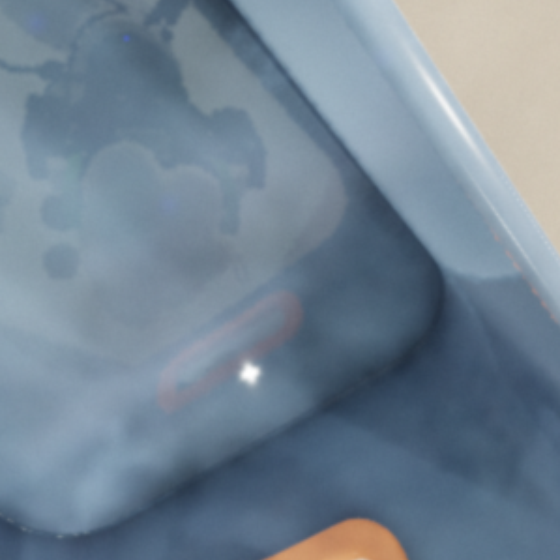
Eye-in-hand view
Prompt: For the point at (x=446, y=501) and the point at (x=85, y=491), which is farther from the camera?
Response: point at (x=85, y=491)

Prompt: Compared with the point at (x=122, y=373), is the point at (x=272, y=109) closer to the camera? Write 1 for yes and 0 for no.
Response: 1

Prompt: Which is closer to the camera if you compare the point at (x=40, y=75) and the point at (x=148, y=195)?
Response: point at (x=40, y=75)

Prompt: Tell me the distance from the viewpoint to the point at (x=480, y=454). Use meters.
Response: 0.164

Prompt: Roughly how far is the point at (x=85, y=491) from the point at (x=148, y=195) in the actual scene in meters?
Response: 0.128

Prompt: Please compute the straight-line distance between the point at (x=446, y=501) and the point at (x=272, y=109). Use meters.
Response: 0.110

